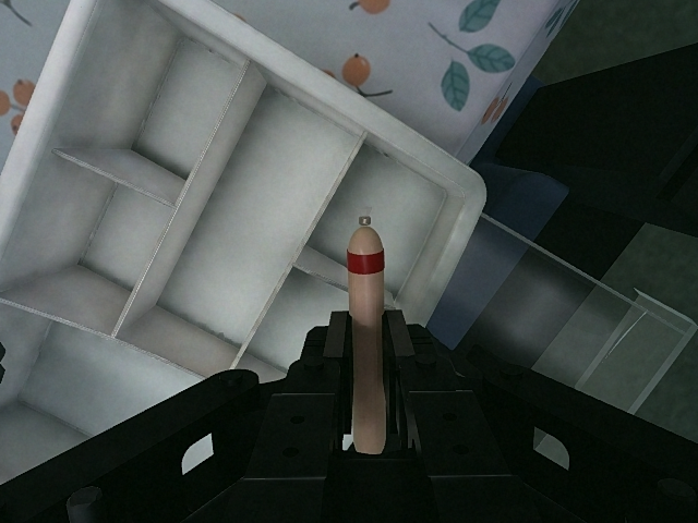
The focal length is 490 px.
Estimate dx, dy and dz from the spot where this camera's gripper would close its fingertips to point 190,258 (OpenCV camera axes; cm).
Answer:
(-7.8, -2.8, 7.1)

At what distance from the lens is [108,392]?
0.242 meters

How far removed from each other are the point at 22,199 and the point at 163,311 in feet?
0.269

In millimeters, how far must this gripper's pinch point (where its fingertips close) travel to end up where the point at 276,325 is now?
88

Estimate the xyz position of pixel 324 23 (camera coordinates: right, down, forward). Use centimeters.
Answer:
(-1.9, -18.5, 38.1)

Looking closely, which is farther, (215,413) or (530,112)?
(530,112)

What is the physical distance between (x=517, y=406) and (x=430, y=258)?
0.112 metres

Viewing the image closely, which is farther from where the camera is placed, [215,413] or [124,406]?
[124,406]

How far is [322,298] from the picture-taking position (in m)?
0.228

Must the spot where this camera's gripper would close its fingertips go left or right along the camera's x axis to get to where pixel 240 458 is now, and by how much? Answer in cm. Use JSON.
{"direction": "left", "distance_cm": 3.0}

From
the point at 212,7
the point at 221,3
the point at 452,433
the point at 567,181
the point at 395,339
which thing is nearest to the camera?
the point at 452,433

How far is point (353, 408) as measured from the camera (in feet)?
0.518

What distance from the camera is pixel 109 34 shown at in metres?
0.158

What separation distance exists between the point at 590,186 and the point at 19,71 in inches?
24.40

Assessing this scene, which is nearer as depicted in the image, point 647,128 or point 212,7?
point 212,7

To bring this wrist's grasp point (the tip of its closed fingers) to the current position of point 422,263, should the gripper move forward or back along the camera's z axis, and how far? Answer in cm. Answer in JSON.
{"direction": "forward", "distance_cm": 6.1}

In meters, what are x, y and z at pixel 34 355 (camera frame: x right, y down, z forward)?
(-0.152, 0.045, 0.236)

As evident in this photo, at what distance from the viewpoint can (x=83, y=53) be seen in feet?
0.497

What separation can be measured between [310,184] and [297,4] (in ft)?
0.764

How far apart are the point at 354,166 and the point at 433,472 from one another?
0.522ft

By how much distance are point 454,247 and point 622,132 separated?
41.0cm

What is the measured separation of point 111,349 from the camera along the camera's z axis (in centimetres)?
23.6

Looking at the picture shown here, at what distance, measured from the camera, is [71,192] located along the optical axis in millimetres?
187

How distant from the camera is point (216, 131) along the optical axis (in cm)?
17.2

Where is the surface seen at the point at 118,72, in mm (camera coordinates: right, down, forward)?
(-82, -67, 174)

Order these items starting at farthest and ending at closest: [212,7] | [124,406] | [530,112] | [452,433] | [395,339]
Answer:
[530,112] > [124,406] > [212,7] > [395,339] > [452,433]

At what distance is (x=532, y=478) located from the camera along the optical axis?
10.4cm
